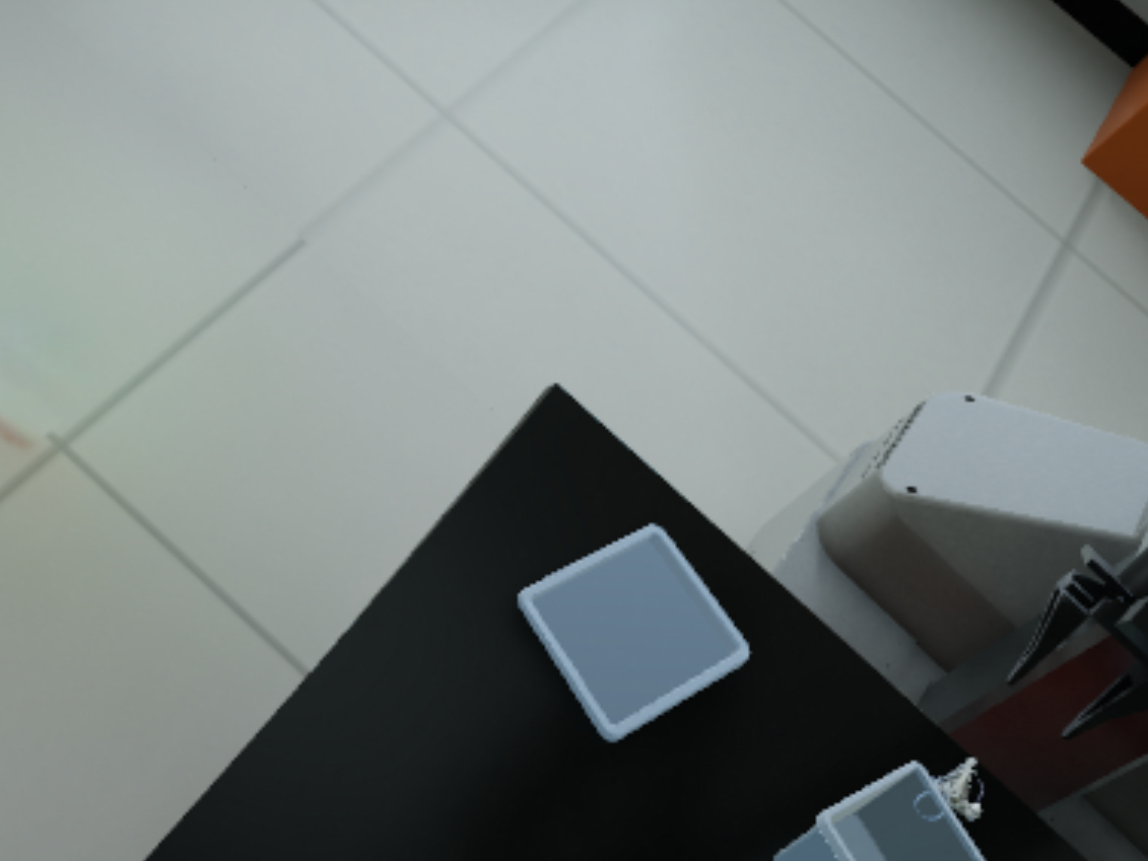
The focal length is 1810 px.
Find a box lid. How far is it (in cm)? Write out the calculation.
Position in the image: (634, 643)
Endpoints: (590, 556), (681, 702)
Apparent size = √((681 − 590)² + (702 − 556)²) = 172 px
Physical size ≈ 12.8 cm
Depth = focal length × physical size ÷ apparent size = 1810 × 12.8 ÷ 172 = 134.7 cm
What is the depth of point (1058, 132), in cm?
305.7
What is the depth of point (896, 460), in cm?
180.3
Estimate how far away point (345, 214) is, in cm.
218.0
